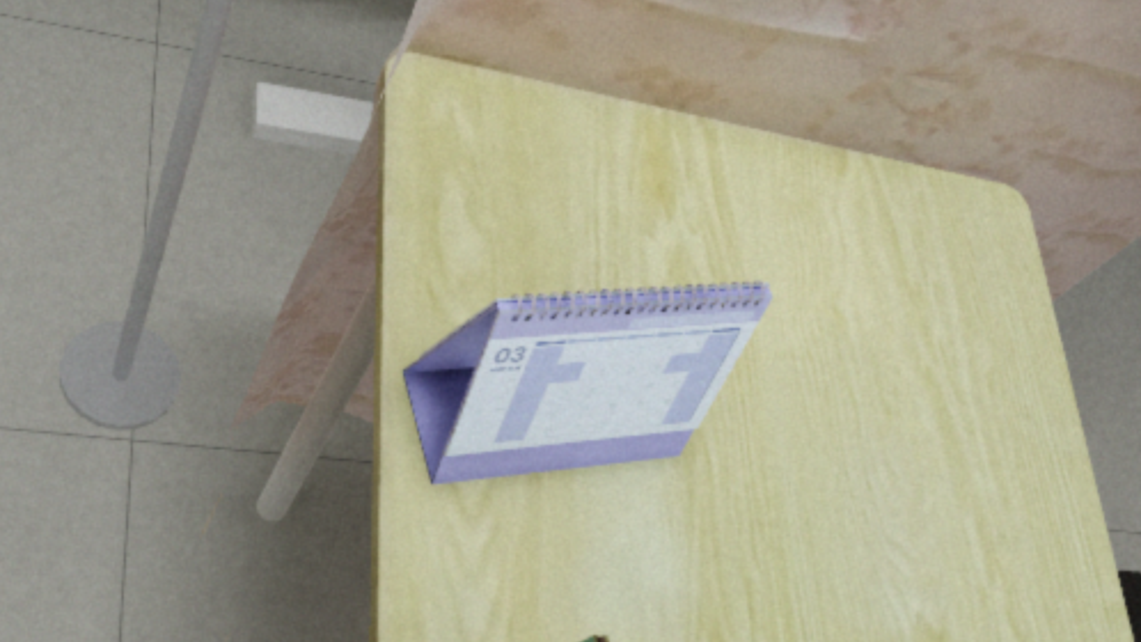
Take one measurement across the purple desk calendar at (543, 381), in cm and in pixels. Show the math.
True size ≈ 22.2 cm
Endpoints: (408, 397), (737, 359)
Size in pixels = √((737 - 408)² + (397 - 359)²) = 331 px
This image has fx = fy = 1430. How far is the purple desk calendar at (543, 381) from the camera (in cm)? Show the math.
Depth = focal length · true size / size in pixels = 1430 · 22.2 / 331 = 95.9 cm
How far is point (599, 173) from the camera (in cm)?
112.3
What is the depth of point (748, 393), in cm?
107.5
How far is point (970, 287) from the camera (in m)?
1.214
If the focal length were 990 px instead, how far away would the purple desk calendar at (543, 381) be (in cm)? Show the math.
Depth = focal length · true size / size in pixels = 990 · 22.2 / 331 = 66.4 cm
